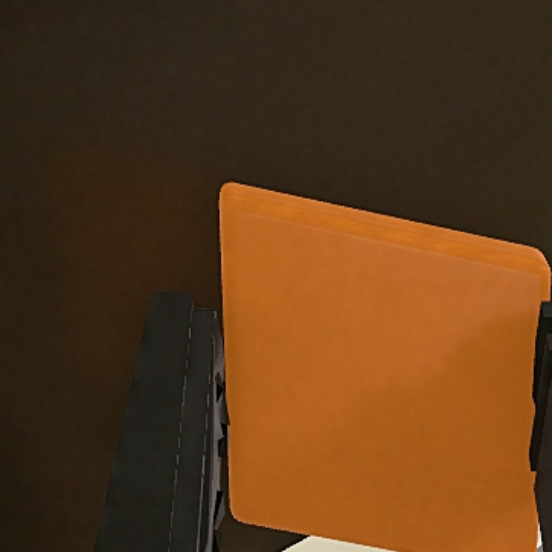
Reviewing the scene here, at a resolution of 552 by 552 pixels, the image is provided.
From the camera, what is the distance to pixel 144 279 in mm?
162

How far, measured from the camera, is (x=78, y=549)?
0.16 meters

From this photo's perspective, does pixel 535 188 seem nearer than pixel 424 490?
No

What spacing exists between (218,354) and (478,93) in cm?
6.7

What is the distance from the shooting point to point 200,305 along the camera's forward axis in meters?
0.17

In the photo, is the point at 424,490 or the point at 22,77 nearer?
the point at 424,490

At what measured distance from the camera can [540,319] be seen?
122mm

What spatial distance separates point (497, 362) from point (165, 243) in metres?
0.05

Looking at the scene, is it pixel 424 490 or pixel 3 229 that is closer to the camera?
pixel 424 490

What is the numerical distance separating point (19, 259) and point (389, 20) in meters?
0.05

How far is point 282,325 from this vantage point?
0.407ft

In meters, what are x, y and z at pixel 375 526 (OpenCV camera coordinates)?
(0.009, 0.024, 0.132)

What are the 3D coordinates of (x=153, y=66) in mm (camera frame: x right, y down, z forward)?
(-14, -24, 159)

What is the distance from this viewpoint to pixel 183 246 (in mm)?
163

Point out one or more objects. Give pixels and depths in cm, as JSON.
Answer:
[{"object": "carrot slice", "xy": [378, 415], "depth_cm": 12.8}]

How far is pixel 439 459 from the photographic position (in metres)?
0.13

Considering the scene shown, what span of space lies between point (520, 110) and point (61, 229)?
0.200 ft

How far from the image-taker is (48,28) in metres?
0.15
